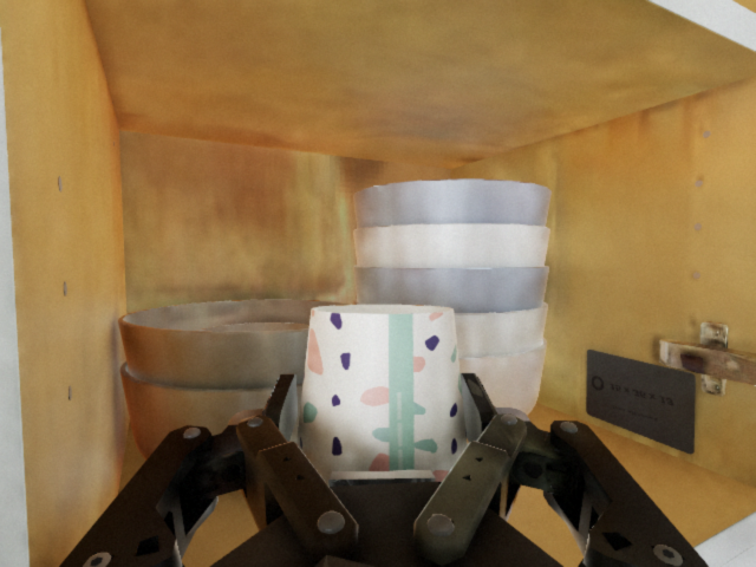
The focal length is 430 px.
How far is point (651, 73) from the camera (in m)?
0.257
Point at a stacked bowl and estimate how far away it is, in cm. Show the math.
Location: (372, 245)
Edge pixels: (354, 245), (547, 245)
Apparent size = 547 - 354 = 193 px
Real size: about 15.7 cm
Depth = focal length * real size / apparent size = 430 * 15.7 / 193 = 35.0 cm
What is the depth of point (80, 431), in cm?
14.6
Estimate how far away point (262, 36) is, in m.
0.213
